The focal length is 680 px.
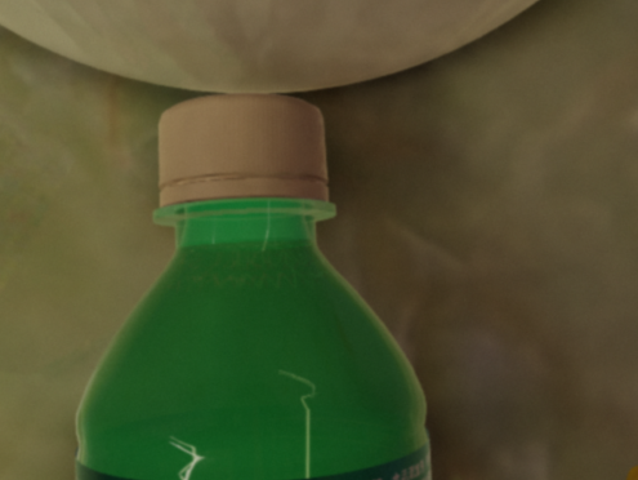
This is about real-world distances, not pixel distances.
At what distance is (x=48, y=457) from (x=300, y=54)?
102mm

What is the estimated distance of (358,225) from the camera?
15.8cm

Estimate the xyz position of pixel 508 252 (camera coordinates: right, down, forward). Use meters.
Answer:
(0.043, 0.003, 0.160)

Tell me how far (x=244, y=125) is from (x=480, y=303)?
0.250ft

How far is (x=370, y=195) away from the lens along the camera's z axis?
158mm

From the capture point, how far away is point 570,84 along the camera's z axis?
6.46 inches

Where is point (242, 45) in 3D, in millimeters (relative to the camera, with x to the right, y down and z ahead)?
(-13, -34, 119)

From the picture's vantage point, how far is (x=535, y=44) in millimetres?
164

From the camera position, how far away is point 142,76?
147 millimetres

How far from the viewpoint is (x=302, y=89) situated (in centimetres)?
15.4

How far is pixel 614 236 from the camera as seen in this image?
0.16 metres

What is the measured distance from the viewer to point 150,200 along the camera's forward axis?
0.15 m

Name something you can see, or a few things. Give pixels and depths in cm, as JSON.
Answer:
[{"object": "green plastic bottle", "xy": [231, 383], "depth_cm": 9.5}]

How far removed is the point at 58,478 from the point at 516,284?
113mm
